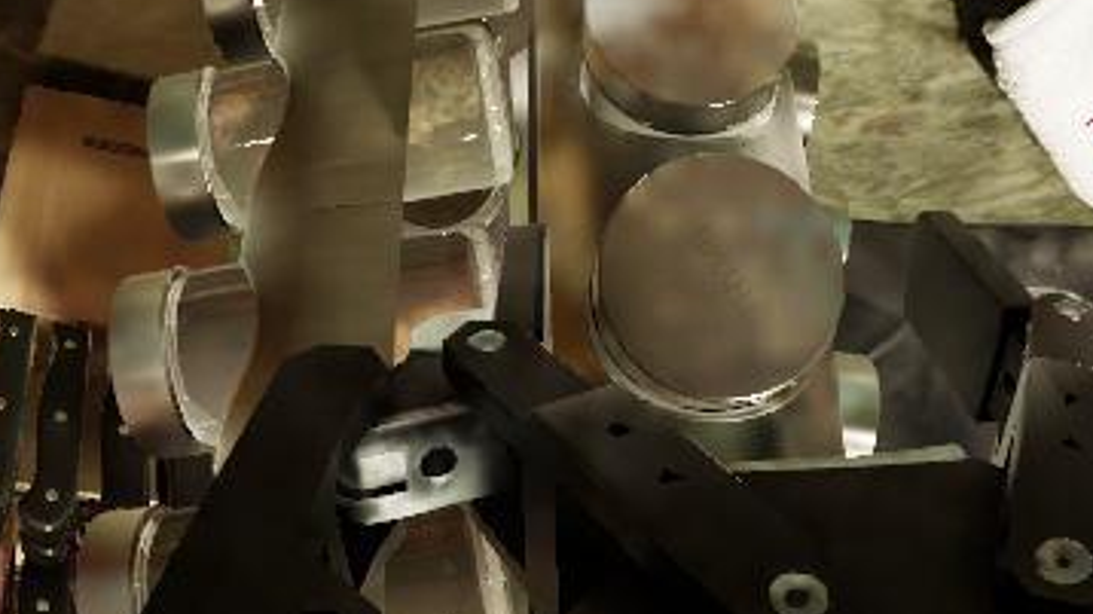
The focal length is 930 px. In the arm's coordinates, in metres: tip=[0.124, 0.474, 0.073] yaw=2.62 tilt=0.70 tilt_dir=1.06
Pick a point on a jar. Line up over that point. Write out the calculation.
Jar: at (212, 307)
Where the gripper would land: (721, 233)
Offset right in the image ≈ -0.104 m
Offset up in the image ≈ -0.019 m
Image right, in the arm's axes = (cos(yaw), sin(yaw)) = (cos(2.62), sin(2.62)) = (-0.867, 0.498)
Image up, in the arm's axes = (-sin(yaw), cos(yaw)) = (-0.498, -0.867)
Move = offset right · image right + offset up · image up = -0.104 · (-0.867, 0.498) + (-0.019) · (-0.498, -0.867) = (0.100, -0.035) m
New position = tip + move = (0.124, 0.474) + (0.100, -0.035) = (0.224, 0.439) m
Distance to move = √(0.100² + (-0.035)²) = 0.106 m
Lined up to begin with (within 0.02 m)? 0.106 ≥ 0.02, so no
